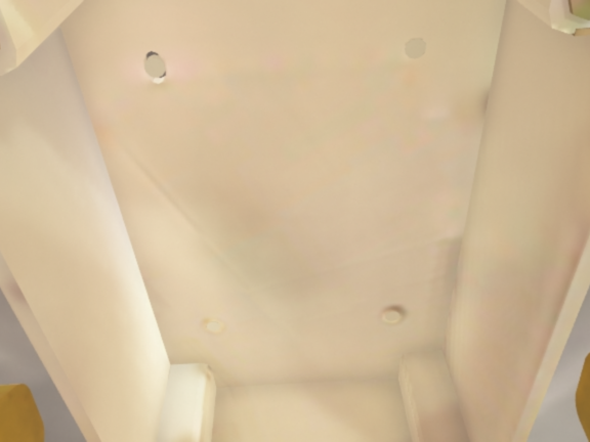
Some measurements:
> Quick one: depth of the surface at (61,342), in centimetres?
About 7.1 cm.
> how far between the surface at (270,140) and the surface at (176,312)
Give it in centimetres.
Estimated: 4.6 cm.
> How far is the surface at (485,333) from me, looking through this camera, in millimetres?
Its depth is about 95 mm.
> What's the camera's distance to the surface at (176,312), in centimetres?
Depth: 11.4 cm.
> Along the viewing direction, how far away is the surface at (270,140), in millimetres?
89 mm.
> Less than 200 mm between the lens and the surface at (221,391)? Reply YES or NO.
YES.
